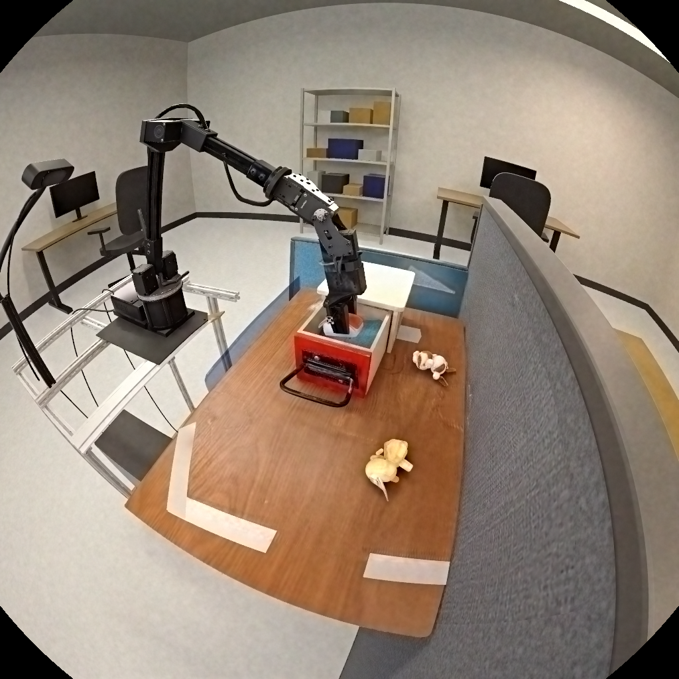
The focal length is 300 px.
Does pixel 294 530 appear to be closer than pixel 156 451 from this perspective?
Yes

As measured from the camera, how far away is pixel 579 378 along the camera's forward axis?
0.141 metres

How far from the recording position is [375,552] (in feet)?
0.871

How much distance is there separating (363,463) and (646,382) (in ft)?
3.101

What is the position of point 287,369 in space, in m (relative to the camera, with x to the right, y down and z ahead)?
(-0.087, 0.050, 0.490)

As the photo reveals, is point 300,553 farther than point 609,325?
Yes

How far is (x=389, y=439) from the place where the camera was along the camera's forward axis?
1.276ft

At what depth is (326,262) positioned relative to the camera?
37.8cm

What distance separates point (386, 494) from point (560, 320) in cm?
26.1

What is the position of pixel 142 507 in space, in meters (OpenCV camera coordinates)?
(-0.248, 0.211, 0.274)

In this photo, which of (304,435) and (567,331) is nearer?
(567,331)

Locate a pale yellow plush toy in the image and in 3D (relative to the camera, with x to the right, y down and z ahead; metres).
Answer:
(392,458), at (0.066, 0.147, 0.343)

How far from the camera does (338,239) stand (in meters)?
0.350

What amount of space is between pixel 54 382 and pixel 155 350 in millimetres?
239

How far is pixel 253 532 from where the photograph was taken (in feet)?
0.905

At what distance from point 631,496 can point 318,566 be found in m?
0.291

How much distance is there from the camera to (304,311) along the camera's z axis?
0.632 m

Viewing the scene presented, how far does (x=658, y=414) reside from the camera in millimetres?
94

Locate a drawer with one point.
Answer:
[321,351]
